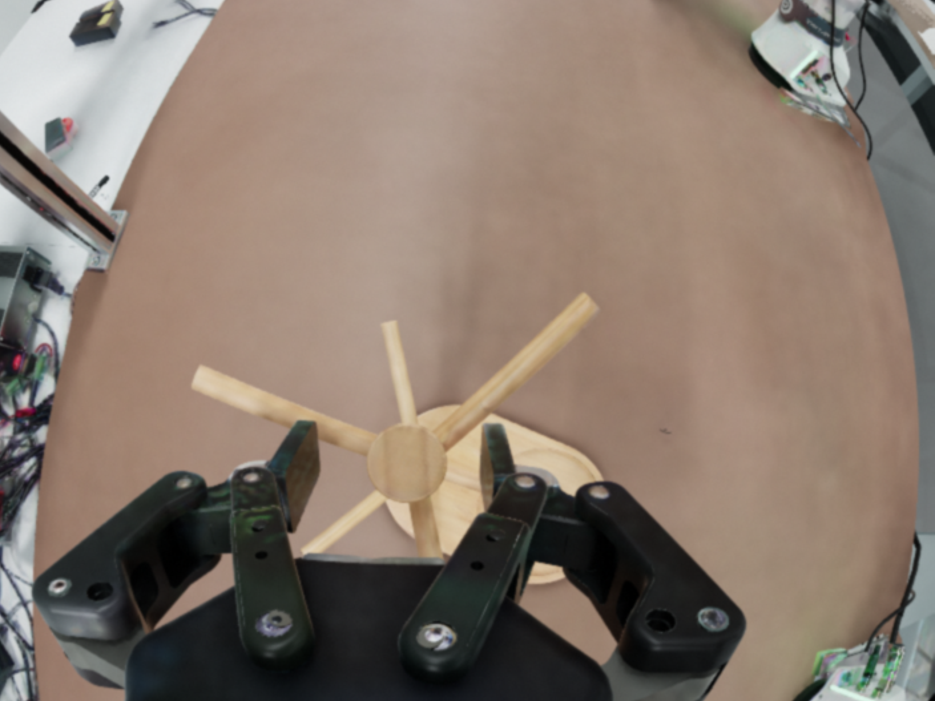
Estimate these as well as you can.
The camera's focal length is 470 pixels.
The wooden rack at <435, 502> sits 25.8 cm from the gripper's fingertips.
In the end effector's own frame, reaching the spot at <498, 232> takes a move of 8.3 cm right, 6.3 cm up and 34.8 cm forward.
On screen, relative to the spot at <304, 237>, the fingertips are lower.
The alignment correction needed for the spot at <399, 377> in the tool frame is 0.8 cm left and 1.4 cm down.
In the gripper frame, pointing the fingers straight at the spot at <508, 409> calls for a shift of 8.5 cm right and 9.7 cm down.
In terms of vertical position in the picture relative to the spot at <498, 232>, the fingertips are further down.
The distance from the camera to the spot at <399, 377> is 27.6 cm.
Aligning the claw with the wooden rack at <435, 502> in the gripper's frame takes 1.6 cm right and 16.4 cm down.
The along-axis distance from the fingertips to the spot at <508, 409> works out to 25.4 cm.
